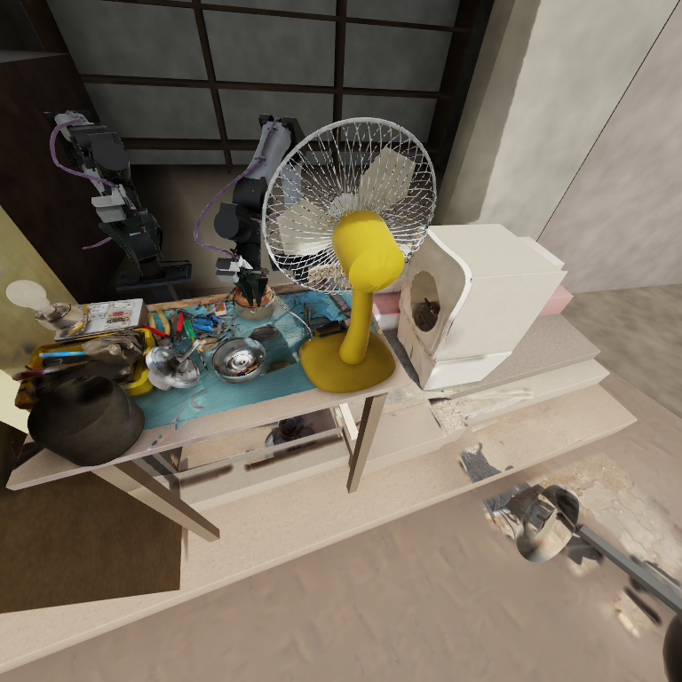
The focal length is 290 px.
Compare the depth of the silver disc at (174, 374) and the dark cylinder at (84, 429). Which is farther?
The silver disc, I'd say.

Tell me if the dark cylinder at (84, 429) would slide into a 24 cm opening without touching the sides.
Yep

Determine the physical width of the silver motor end cover at (228, 363). Answer in centimeters.
Somewhere near 13.9 cm.

